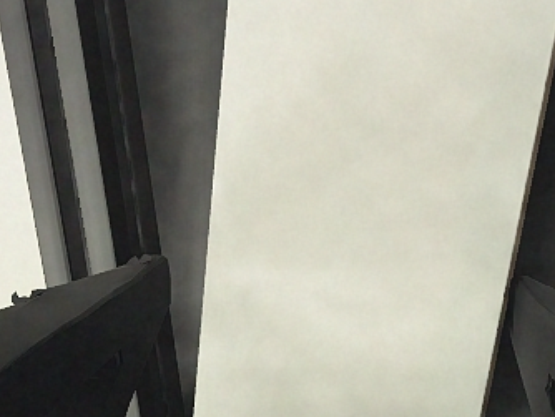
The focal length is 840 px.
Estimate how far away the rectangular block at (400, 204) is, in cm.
16.4
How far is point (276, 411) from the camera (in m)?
0.175
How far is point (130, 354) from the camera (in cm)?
14.2
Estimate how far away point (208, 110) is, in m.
0.194
